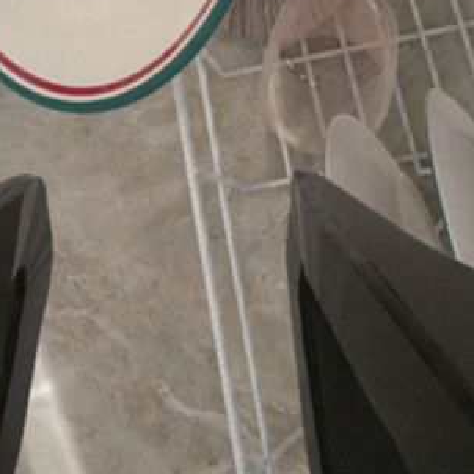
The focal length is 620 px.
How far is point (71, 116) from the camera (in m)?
0.46
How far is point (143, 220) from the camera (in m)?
0.43
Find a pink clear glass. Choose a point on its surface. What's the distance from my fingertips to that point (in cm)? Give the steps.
Where the fingertips would meet: at (166, 221), depth ≈ 9.0 cm
Pink clear glass: at (328, 43), depth ≈ 31.6 cm
Forward = object depth - fingertip depth = 31.6 - 9.0 = 22.6 cm
Right of the fingertips ≈ 6.6 cm
Down from the fingertips ≈ -6.5 cm
Straight-line distance = √(forward² + right² + down²) = √(22.6² + 6.6² + (-6.5)²) = 24.4 cm
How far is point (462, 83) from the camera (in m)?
0.42
